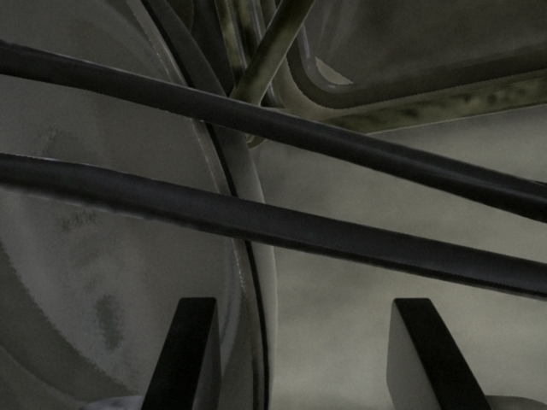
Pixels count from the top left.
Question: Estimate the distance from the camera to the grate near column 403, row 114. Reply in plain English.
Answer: In this image, the depth of the grate near column 403, row 114 is roughly 5.5 inches.

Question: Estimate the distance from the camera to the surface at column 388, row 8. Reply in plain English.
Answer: In camera coordinates, the surface at column 388, row 8 has a depth of 6.2 inches.

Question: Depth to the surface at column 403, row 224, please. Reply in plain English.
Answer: The camera sees the surface at column 403, row 224 at a depth of 6.4 inches.

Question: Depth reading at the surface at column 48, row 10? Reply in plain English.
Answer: The range from the camera to the surface at column 48, row 10 is 5.8 inches.

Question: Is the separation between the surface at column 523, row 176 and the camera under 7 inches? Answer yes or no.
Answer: Yes.

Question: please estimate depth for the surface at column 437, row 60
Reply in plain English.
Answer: The scene depth at the surface at column 437, row 60 is 5.9 inches.

